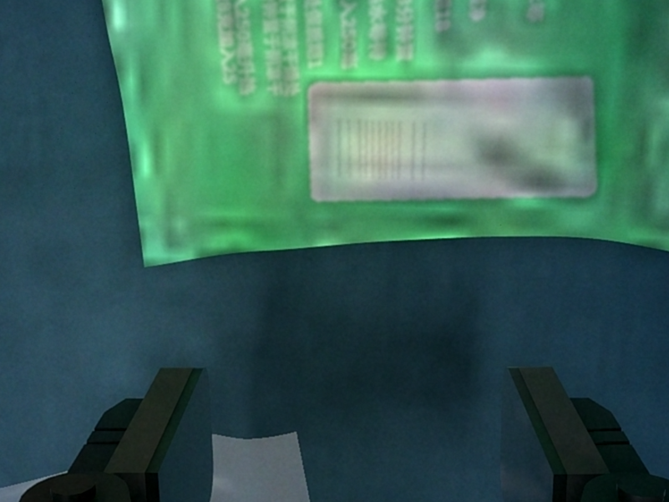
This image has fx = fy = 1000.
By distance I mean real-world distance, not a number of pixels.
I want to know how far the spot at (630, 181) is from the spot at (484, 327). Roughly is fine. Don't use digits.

four centimetres

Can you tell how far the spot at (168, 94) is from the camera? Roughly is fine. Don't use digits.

seventeen centimetres

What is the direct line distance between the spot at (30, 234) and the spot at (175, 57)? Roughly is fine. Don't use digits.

four centimetres

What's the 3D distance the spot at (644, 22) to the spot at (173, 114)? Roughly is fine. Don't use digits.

eight centimetres

